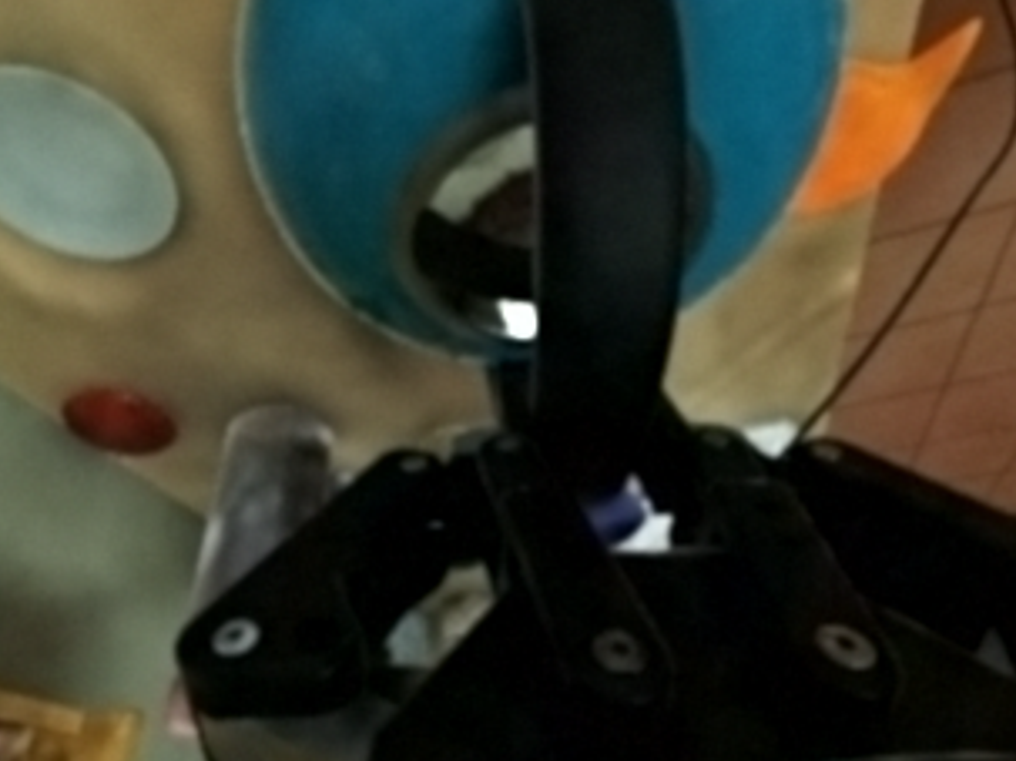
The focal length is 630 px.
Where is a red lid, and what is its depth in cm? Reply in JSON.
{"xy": [129, 430], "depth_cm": 44.7}
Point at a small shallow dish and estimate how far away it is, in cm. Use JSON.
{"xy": [95, 165], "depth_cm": 29.1}
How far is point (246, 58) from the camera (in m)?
0.186
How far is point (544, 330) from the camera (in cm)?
12.2
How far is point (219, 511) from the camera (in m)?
0.401
